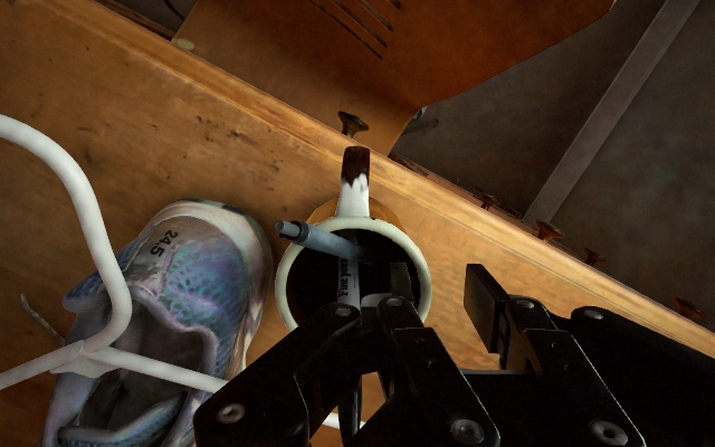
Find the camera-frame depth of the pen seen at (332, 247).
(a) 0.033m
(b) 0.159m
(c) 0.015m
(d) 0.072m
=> (b)
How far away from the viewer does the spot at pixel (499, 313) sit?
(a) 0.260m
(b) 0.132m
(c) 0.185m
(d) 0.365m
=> (b)
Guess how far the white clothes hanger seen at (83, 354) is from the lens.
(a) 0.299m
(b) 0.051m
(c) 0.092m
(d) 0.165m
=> (d)
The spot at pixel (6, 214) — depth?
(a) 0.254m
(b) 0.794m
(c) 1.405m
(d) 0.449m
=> (a)
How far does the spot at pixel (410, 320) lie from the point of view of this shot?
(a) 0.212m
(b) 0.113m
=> (b)
